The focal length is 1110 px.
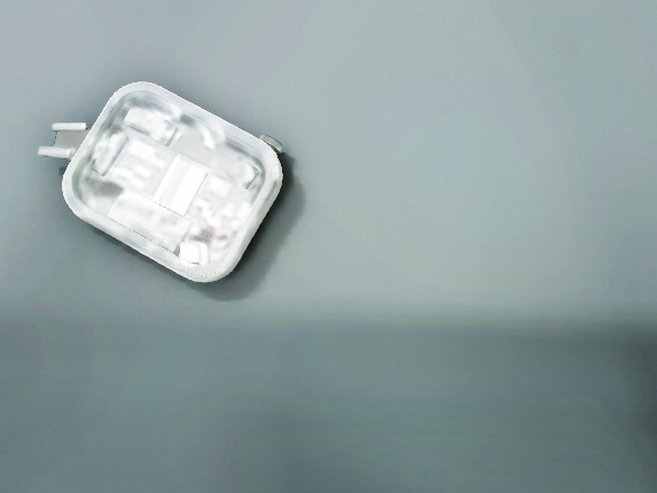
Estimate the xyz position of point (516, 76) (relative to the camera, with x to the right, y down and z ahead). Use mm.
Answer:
(45, -41, 267)

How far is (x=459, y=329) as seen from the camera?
25.7cm

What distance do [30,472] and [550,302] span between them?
0.425 feet

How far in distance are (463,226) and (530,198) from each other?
0.017 m

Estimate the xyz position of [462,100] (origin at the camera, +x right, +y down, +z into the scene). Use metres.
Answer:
(0.032, -0.035, 0.266)

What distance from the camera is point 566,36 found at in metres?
0.269

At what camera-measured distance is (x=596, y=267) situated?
0.847 ft

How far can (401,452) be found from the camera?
26.4 centimetres

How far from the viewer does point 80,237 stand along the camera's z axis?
0.851ft

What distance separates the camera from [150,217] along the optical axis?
25.1 centimetres

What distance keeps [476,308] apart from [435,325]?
0.033ft

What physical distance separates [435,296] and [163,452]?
0.243ft

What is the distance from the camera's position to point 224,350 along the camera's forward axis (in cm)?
25.8

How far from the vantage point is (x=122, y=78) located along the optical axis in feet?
0.875
